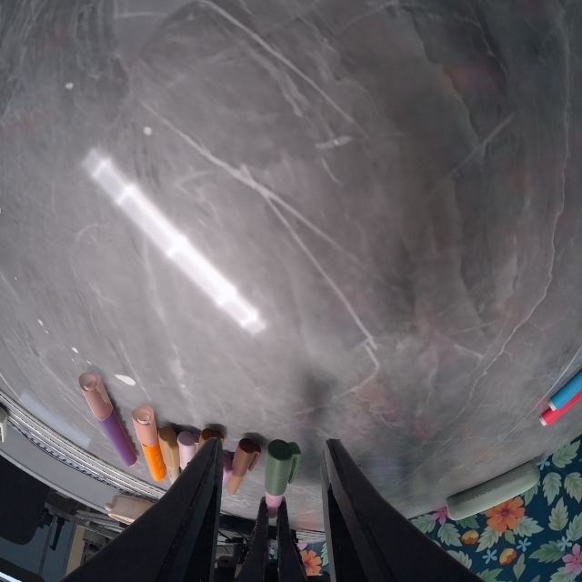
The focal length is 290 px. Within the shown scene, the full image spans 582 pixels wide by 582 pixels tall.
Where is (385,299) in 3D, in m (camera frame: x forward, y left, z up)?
(0.117, -0.039, -0.004)

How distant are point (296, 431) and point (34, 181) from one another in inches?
7.95

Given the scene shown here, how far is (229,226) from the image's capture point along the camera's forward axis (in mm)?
99

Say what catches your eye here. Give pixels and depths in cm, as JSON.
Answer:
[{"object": "blue pen", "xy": [568, 394], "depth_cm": 16.9}, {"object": "grey-green case", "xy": [516, 476], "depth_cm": 30.8}, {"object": "green pen cap", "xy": [275, 483], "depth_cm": 13.0}, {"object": "purple pen", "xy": [120, 443], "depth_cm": 18.0}, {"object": "brown pen cap", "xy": [251, 454], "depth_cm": 17.3}]

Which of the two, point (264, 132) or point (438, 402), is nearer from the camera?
point (264, 132)

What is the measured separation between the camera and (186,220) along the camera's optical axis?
97 millimetres

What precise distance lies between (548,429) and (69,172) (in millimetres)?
506

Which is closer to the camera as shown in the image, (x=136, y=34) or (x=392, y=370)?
(x=136, y=34)

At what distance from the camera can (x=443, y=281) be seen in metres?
0.112

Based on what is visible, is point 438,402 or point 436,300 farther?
point 438,402

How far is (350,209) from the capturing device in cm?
9.5

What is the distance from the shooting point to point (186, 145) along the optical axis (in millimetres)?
82

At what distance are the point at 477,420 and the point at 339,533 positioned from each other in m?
0.190

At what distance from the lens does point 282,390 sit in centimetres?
15.1

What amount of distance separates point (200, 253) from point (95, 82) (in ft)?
0.251

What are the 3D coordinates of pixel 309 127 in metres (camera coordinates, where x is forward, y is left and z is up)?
(0.080, -0.006, 0.050)

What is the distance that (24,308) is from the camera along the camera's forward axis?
0.119 m

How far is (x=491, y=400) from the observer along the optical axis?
17.3 centimetres
